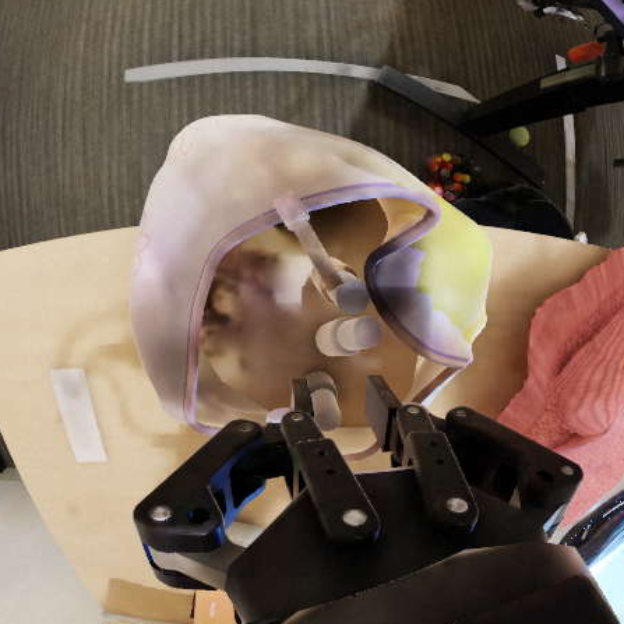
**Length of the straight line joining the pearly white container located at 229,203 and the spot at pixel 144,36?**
1091 millimetres

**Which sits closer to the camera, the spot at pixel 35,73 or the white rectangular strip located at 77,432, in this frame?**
The white rectangular strip located at 77,432

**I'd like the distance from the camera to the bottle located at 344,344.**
171 millimetres

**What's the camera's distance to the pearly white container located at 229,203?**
128 millimetres

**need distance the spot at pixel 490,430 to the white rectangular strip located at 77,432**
312 millimetres

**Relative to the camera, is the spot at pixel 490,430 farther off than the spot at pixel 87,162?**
No

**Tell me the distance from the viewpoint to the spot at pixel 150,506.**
73 millimetres

